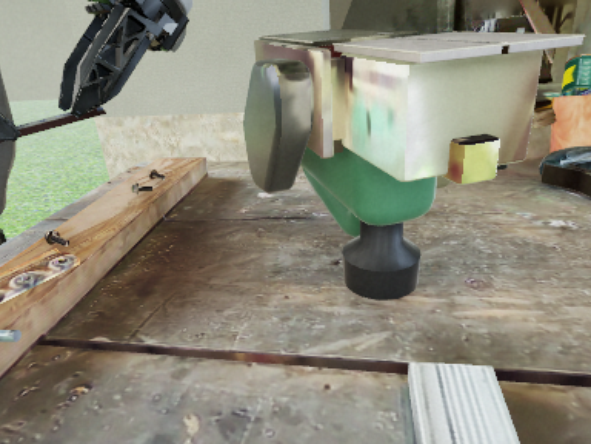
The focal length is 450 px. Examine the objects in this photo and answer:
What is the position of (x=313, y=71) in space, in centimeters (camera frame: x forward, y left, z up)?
(24.3, -1.0, 8.2)

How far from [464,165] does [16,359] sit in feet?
0.89

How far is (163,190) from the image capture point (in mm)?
448

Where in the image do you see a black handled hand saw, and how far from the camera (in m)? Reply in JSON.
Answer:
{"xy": [584, 170], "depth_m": 0.431}

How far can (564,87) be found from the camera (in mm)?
1283

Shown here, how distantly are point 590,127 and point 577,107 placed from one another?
0.211 feet

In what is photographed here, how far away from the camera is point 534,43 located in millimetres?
183

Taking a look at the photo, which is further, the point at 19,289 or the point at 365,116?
the point at 19,289

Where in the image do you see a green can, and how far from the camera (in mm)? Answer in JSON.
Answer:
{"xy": [580, 67], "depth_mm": 1266}

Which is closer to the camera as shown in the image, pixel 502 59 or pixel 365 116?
pixel 502 59

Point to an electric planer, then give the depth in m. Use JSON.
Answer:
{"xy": [468, 88], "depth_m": 0.198}

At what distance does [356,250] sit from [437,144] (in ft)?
0.35

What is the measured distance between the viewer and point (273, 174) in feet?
0.97

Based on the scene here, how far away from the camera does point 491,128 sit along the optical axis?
0.21 meters

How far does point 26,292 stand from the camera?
0.947 ft

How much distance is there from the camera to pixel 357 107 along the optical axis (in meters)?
0.24

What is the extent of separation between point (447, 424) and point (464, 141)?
0.12 meters

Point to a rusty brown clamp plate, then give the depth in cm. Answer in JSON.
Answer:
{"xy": [8, 289], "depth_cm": 28.3}

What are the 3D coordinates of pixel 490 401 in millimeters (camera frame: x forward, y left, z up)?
(205, -88, -81)

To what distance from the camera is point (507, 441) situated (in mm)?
186

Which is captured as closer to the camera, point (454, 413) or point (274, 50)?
point (454, 413)
